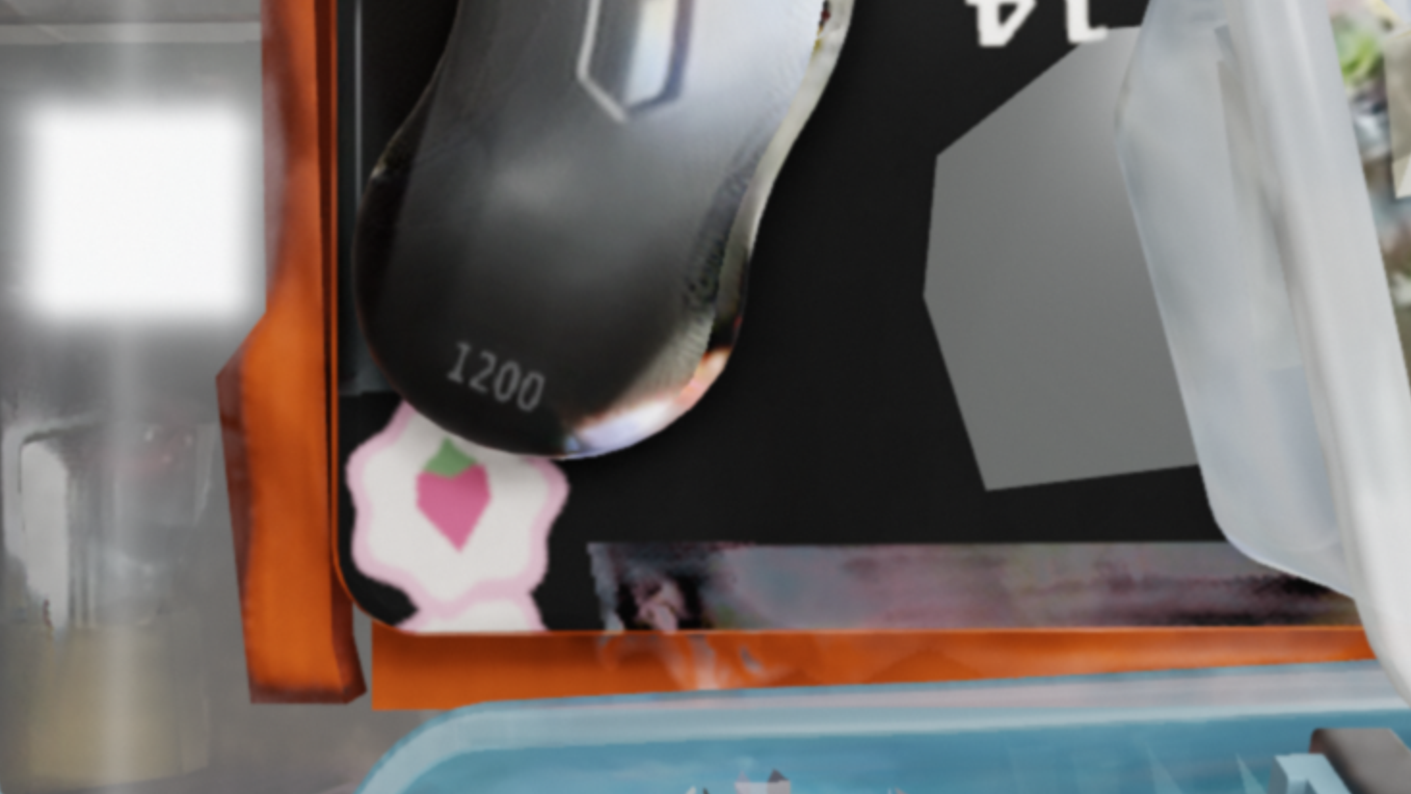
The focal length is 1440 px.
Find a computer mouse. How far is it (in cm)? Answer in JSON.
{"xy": [617, 249], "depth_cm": 24.5}
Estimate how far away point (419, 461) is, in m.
0.271
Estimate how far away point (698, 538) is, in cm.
27.0
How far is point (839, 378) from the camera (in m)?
0.270
